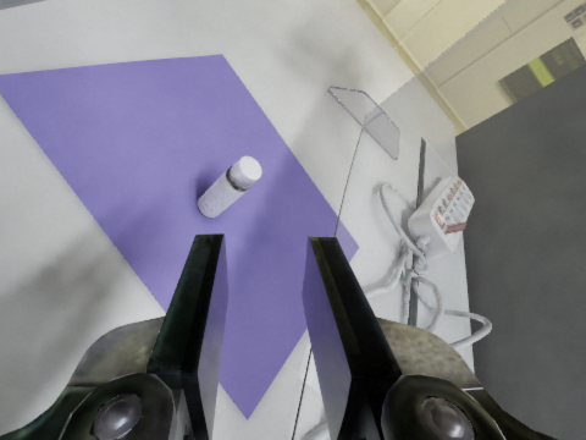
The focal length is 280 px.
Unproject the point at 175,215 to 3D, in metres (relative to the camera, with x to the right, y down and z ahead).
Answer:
(-0.107, -0.004, 0.239)

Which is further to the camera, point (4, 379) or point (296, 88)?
point (296, 88)

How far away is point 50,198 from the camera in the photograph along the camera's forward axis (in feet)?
0.593

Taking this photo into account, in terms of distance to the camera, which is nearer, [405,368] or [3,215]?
[405,368]

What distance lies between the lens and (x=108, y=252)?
0.194 m

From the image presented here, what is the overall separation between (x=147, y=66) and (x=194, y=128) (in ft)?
0.266

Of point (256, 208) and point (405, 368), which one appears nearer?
point (405, 368)

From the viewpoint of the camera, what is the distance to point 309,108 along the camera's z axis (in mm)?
472

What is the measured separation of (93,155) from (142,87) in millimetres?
99

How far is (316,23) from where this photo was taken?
2.075 feet

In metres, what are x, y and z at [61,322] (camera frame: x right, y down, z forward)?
(-0.150, 0.066, 0.162)

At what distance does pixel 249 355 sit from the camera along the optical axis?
9.45 inches

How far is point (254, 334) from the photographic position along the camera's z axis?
251 mm

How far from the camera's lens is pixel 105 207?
0.663 ft

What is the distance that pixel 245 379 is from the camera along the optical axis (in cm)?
23.0

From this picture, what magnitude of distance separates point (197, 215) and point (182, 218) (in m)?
0.015

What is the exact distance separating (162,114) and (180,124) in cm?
1.9
